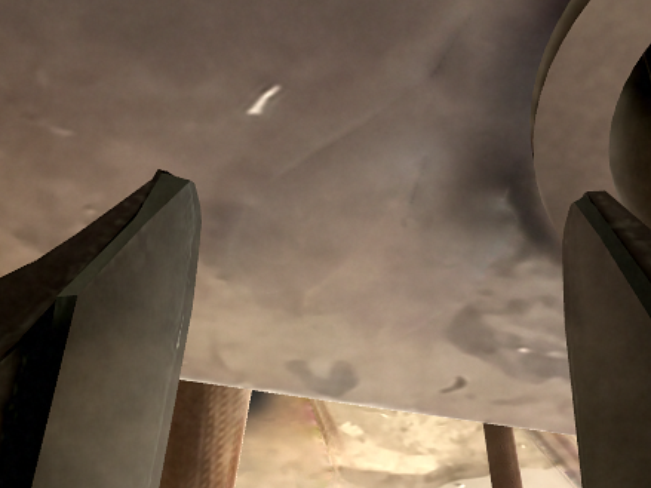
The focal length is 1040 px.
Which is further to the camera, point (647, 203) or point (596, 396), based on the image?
point (647, 203)

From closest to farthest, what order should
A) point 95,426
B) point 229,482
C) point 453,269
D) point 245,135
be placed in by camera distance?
1. point 95,426
2. point 245,135
3. point 453,269
4. point 229,482

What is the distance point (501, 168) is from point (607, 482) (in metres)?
0.171

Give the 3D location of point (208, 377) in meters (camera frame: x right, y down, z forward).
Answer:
(-0.040, 0.045, 0.352)

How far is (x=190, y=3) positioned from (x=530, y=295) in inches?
5.34

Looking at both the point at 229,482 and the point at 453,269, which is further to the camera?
the point at 229,482

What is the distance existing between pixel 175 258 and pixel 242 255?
172mm

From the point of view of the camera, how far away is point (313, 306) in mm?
325

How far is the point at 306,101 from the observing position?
272 millimetres

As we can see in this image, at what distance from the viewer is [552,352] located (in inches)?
13.10

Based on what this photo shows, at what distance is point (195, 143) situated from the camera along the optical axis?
28.4 cm

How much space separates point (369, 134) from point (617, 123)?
74 mm

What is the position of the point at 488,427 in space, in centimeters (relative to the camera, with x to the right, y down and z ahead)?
(22.9, 25.9, 145.8)

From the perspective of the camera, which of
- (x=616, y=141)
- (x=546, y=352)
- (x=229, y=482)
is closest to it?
(x=616, y=141)

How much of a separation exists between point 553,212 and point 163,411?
11.3 cm

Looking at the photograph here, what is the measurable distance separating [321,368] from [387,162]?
0.090 metres

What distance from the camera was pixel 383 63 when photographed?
0.862 feet

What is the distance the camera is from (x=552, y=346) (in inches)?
13.02

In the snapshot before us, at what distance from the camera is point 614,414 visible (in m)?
0.116

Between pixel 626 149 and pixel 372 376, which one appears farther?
pixel 372 376

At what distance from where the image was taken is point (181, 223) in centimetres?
14.2

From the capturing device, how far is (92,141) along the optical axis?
286 millimetres

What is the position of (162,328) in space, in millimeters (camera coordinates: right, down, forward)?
(-21, 11, 134)
